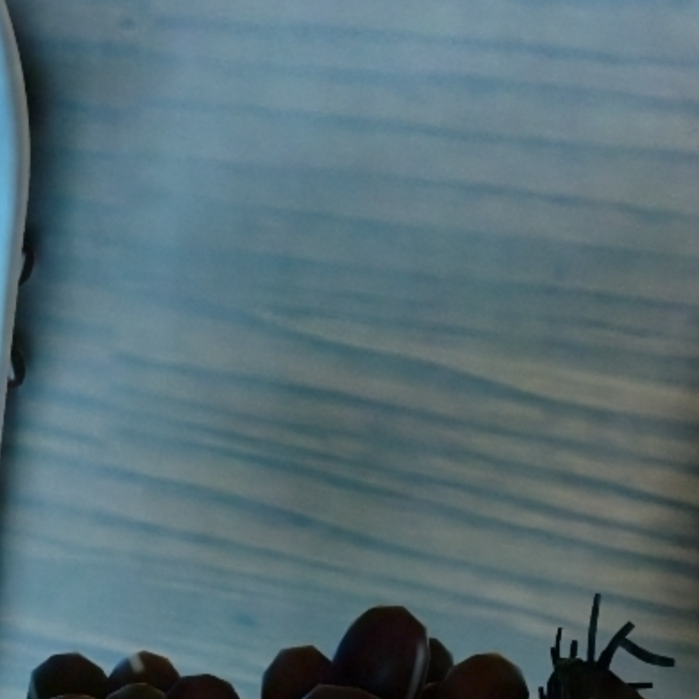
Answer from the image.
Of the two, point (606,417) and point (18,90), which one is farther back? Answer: It's point (606,417).
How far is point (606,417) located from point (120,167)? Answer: The distance is about 0.101 m.
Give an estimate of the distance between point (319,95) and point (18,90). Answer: roughly 0.051 m
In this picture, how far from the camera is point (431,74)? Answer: The camera is 0.217 m from point (431,74).
